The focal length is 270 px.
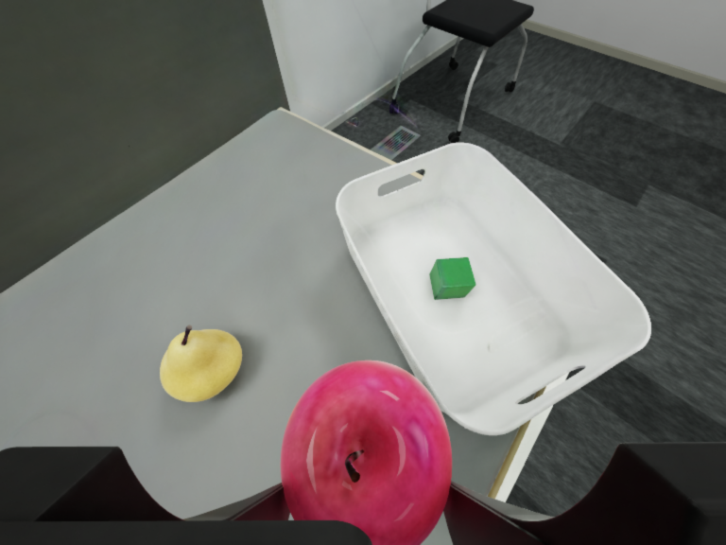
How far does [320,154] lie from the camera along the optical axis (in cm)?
47.9

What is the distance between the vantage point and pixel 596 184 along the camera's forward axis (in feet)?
4.903

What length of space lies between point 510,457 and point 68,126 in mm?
768

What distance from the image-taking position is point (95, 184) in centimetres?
51.2

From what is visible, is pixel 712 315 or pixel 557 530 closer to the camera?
pixel 557 530

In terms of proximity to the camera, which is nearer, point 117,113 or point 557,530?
point 557,530

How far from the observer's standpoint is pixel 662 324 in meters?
1.132

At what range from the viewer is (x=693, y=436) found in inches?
37.27

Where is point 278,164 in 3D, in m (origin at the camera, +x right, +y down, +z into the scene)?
(-0.145, -0.185, 0.469)

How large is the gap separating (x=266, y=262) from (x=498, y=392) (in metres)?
0.323

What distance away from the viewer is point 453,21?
1370 mm

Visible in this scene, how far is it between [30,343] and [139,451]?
204mm

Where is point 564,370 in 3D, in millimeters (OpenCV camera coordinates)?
(191, 92, 259)

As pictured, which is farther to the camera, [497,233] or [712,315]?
[712,315]

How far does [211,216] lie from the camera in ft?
1.370

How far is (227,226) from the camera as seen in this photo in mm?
408

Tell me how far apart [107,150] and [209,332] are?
0.473 metres
